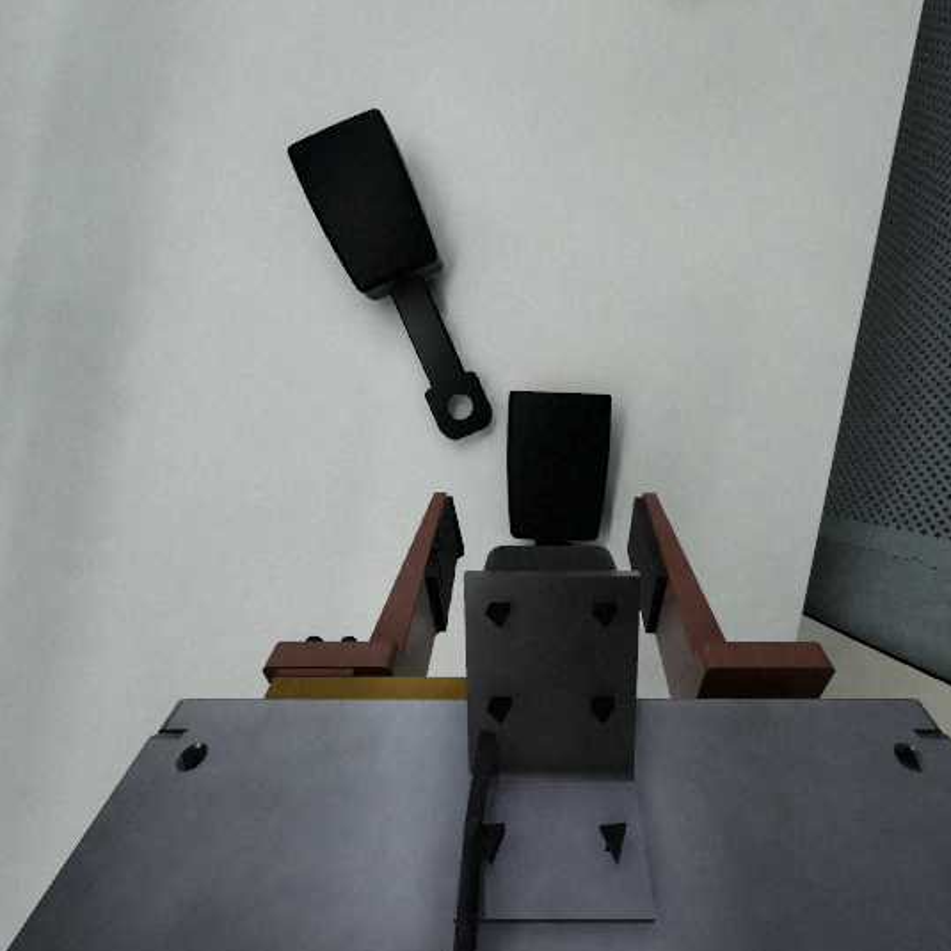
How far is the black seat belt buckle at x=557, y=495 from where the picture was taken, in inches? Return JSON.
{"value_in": 8.6}
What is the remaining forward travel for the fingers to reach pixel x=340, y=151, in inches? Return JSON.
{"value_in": 5.3}
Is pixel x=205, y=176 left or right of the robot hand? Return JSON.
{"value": "left"}
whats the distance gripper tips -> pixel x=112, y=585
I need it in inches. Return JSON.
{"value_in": 10.0}
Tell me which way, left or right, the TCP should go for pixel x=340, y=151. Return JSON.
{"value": "left"}
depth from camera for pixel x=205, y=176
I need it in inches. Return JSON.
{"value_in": 9.8}
